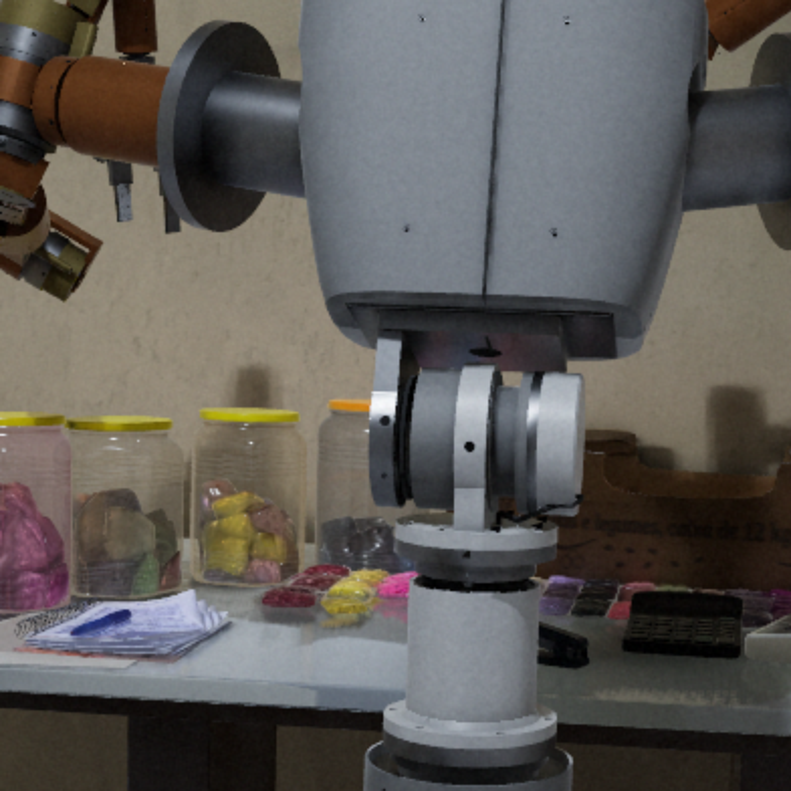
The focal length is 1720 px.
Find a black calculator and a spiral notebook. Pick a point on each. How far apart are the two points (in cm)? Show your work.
Black calculator: at (691, 632), depth ≈ 172.6 cm
Spiral notebook: at (178, 622), depth ≈ 169.6 cm
Difference across the image ≈ 50.9 cm
Depth difference = 172.6 − 169.6 = 3.0 cm
Total distance = √(difference across the image² + depth difference²) = √(50.9² + 3.0²) = 51.0 cm
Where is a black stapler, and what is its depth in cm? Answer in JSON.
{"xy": [570, 654], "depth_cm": 162.3}
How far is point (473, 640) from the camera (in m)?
1.27
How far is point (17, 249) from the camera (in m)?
1.66
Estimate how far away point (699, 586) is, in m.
2.04
